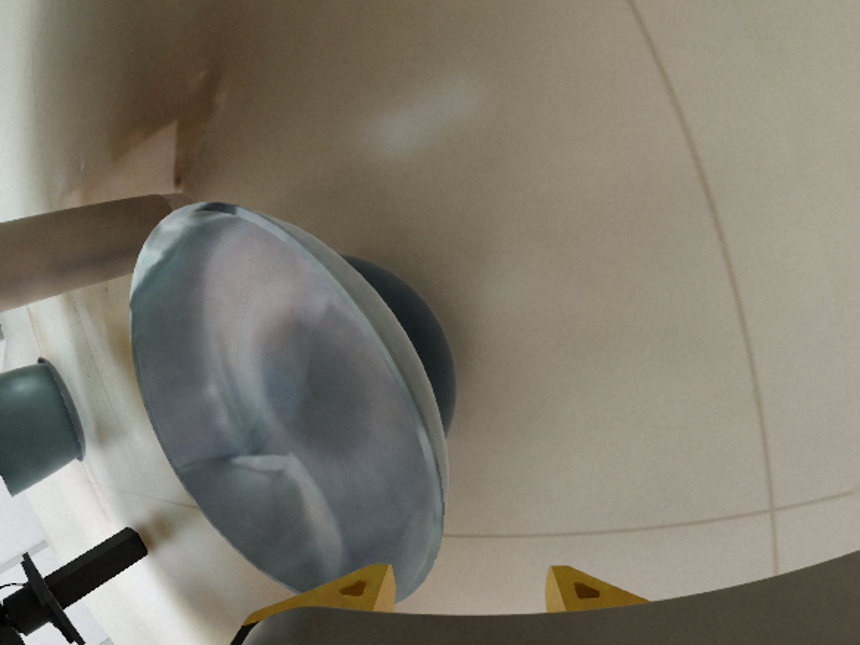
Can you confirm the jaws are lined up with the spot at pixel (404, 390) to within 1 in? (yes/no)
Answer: no
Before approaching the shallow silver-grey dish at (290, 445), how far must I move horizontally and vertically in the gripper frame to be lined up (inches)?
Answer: The in-plane displacement from the gripper axis to the shallow silver-grey dish at (290, 445) amounts to 3.3 in to the left and 1.8 in down.
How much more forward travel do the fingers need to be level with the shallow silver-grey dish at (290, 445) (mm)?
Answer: The axial distance from the jaws to the shallow silver-grey dish at (290, 445) is 92 mm.
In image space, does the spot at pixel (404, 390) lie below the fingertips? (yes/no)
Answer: No.
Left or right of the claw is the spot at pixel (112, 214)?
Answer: Relative to my fingers, the spot at pixel (112, 214) is on my left.
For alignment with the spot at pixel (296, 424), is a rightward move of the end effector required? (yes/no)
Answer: no
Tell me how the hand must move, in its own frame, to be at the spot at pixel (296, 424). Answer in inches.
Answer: The TCP reaches the spot at pixel (296, 424) after a tool-frame translation of 3.0 in to the left, 1.3 in down and 3.6 in forward.
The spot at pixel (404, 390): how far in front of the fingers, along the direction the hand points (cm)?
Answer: To be level with the spot at pixel (404, 390), the gripper must still advance 3.1 cm.
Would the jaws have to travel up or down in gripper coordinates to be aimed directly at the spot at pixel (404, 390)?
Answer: In the gripper's frame, pointing straight at the spot at pixel (404, 390) requires the gripper to move up.
